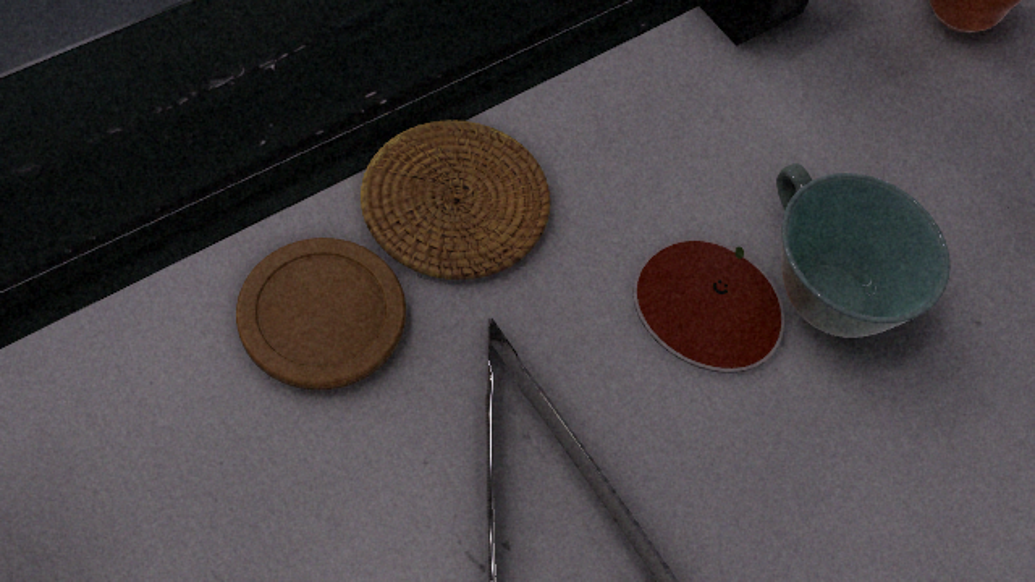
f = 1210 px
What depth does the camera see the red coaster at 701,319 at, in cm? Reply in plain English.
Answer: Seen from the camera, the red coaster at 701,319 lies at a depth of 68.1cm.
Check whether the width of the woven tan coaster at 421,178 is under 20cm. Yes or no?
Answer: yes
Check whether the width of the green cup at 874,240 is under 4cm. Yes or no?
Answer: no
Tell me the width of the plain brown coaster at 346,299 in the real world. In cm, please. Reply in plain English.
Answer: Side to side, the width of the plain brown coaster at 346,299 is about 9.0cm.
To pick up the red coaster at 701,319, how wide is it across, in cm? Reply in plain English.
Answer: The real-world width of the red coaster at 701,319 is close to 9.0cm.
